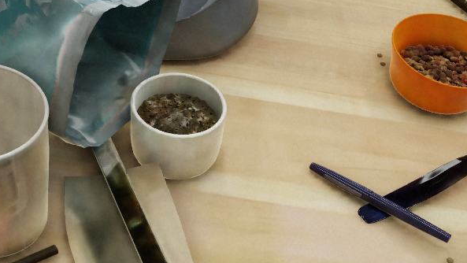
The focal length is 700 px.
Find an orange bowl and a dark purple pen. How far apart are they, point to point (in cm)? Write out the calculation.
Orange bowl: at (431, 31), depth: about 75.0 cm
Dark purple pen: at (357, 188), depth: about 61.6 cm
Offset in the image plane: about 20.2 cm
Depth offset = 75.0 - 61.6 = 13.4 cm
Straight-line distance = sqrt(offset in the image plane^2 + depth offset^2) = sqrt(20.2^2 + 13.4^2) = 24.2 cm
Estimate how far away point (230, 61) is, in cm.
72.0
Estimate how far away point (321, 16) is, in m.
0.792
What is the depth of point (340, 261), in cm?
58.1
